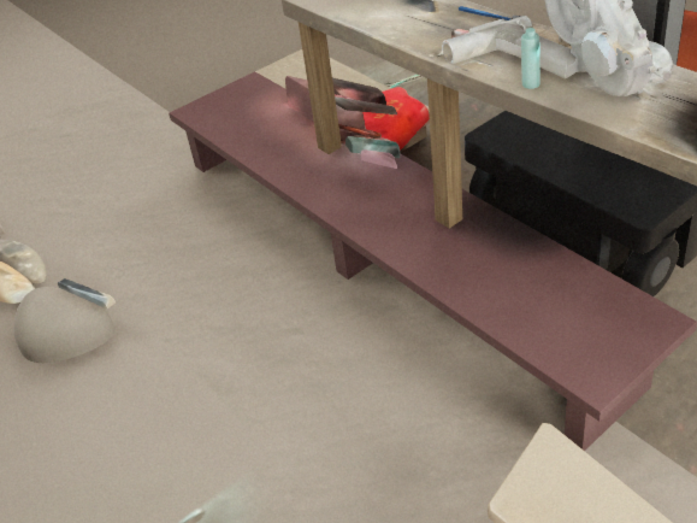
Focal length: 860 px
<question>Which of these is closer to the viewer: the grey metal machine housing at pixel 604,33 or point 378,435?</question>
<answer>grey metal machine housing at pixel 604,33</answer>
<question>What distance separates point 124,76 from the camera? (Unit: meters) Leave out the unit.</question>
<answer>3.32</answer>
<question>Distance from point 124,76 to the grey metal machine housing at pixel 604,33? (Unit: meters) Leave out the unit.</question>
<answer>2.23</answer>
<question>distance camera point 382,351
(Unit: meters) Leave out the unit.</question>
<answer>2.13</answer>
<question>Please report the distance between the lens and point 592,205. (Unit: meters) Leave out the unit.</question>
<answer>2.00</answer>
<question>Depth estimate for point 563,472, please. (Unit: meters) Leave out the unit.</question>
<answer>1.58</answer>
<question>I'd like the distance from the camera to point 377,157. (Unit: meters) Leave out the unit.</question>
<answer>2.36</answer>
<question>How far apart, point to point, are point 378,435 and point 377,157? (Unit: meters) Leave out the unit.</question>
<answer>0.79</answer>
